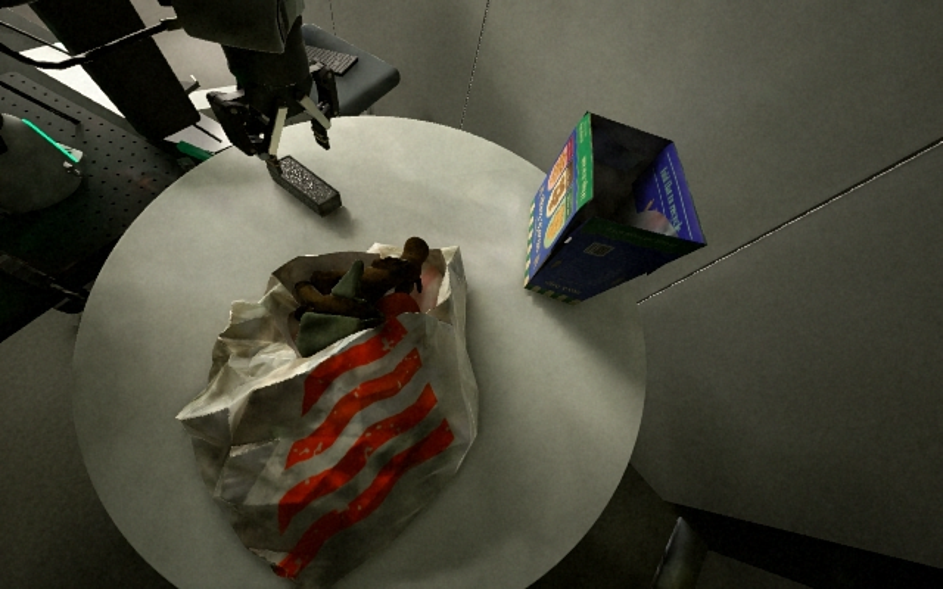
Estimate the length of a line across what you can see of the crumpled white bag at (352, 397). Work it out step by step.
Physical span ~ 36.6 cm
Endpoints: (268, 281), (430, 503)
Span in pixels = sqrt((430 - 268)**2 + (503 - 281)**2) = 275 px
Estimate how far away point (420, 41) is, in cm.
108.1
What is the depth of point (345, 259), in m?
0.45
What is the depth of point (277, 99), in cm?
30.9
